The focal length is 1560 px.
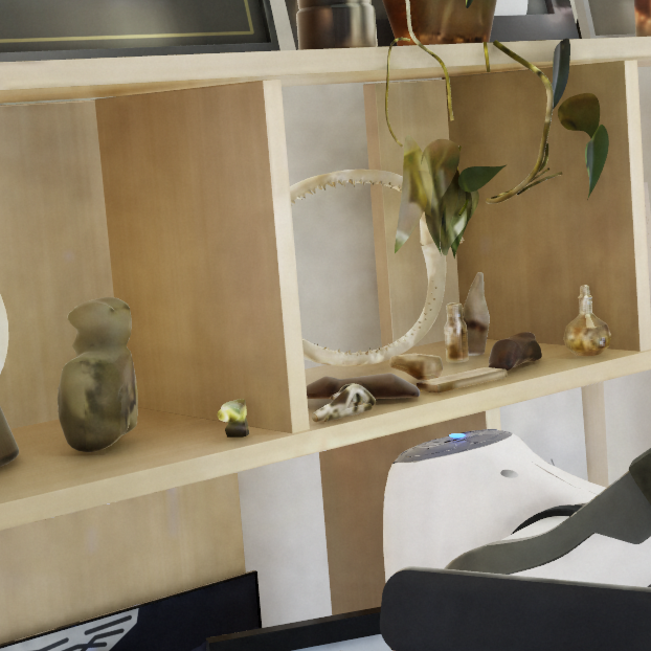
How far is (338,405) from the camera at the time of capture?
1.171 metres

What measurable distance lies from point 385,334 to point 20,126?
1.416ft

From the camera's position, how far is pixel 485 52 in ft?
3.988

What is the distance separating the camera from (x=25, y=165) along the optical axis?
4.076ft

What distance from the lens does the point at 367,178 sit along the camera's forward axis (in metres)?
1.378

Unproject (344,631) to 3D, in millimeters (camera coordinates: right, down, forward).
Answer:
(16, 253, 1291)

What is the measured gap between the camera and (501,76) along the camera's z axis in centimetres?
146.2

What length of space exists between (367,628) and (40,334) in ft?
1.188

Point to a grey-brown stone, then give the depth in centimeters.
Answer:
(83, 402), 110.9 centimeters

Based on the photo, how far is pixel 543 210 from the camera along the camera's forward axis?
1.446 meters

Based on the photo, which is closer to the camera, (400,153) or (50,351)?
(50,351)

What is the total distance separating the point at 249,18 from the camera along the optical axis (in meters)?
1.167

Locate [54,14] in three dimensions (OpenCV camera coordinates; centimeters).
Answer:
(-18.5, -21.3, 106.8)

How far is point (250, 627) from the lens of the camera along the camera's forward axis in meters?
1.387

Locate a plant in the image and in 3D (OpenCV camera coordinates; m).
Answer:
(429,176), at (0.076, -0.109, 1.144)

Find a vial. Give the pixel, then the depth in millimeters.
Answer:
[454, 318], 1388 millimeters

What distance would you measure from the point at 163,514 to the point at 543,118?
1.624ft

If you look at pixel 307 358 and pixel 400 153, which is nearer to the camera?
pixel 307 358

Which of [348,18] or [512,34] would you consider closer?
[348,18]

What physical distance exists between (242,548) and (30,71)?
1.836 feet
